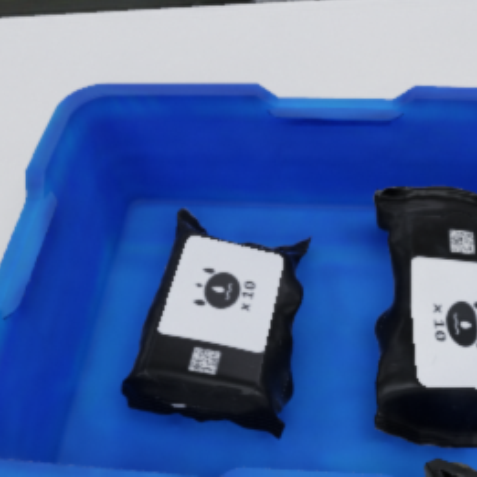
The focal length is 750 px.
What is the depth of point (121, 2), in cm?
193.0
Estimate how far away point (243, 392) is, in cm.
35.2
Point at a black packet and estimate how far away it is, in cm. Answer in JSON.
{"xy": [434, 392], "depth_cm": 35.7}
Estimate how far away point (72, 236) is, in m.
0.411
